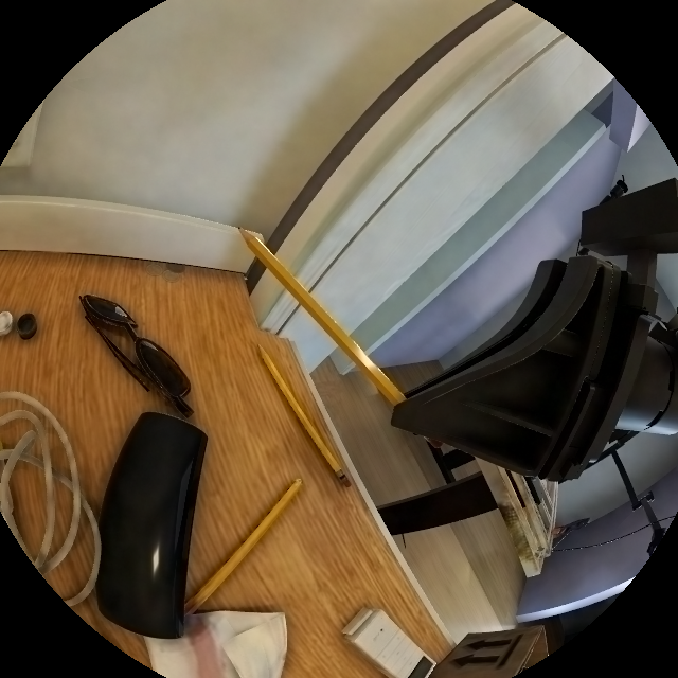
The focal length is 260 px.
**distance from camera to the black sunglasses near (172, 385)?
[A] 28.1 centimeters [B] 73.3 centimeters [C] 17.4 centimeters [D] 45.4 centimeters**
[C]

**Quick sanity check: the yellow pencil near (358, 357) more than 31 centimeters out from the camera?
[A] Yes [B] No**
[B]

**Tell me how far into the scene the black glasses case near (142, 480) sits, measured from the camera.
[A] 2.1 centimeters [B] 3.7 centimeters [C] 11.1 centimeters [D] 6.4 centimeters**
[C]

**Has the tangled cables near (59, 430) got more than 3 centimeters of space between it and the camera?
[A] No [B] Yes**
[B]

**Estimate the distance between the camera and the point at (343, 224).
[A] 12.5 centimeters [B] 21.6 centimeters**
[B]

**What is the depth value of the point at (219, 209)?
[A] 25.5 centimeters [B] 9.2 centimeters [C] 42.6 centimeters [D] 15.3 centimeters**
[A]

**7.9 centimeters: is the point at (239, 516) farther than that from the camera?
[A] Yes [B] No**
[A]

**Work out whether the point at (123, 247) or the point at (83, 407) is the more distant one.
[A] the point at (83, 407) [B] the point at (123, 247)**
[B]

